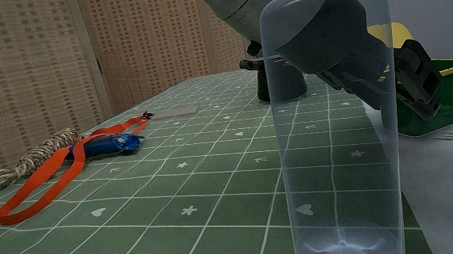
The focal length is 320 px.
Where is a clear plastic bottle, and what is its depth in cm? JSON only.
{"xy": [340, 94], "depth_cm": 12.3}
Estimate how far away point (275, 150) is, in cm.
36.3
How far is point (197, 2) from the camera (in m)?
1.319
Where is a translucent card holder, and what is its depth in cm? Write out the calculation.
Pixel: (183, 110)
Edge pixels: (137, 118), (199, 106)
Size in pixels = sqrt((199 - 137)^2 + (118 - 106)^2) = 63 px
Physical size: about 12.8 cm
Distance from the camera = focal length * physical size / size in pixels = 320 * 12.8 / 63 = 65.0 cm
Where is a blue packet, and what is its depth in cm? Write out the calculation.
Pixel: (127, 142)
Edge pixels: (84, 149), (145, 137)
Size in pixels = sqrt((145 - 84)^2 + (149 - 137)^2) = 62 px
Physical size: about 8.9 cm
Distance from the camera = focal length * physical size / size in pixels = 320 * 8.9 / 62 = 45.9 cm
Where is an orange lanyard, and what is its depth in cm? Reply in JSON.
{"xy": [19, 197], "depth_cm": 36.4}
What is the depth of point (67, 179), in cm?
39.7
